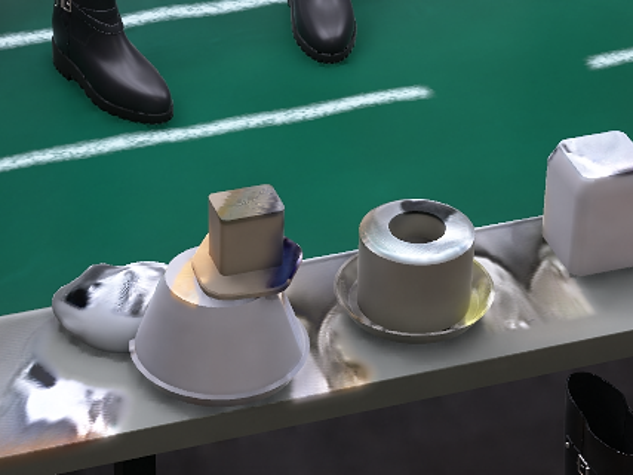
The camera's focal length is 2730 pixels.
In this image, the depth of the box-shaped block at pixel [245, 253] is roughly 3.07 meters.
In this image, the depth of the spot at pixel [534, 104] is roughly 3.68 meters.
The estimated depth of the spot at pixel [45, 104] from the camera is 3.65 meters.
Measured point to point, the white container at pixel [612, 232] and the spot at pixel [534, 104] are 0.43 meters apart.
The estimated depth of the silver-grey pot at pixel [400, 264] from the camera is 3.15 meters.
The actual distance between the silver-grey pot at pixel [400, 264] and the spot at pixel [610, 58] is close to 0.75 meters.
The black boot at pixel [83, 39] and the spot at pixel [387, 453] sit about 0.94 meters from each other.
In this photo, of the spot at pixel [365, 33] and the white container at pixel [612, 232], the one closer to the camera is the white container at pixel [612, 232].
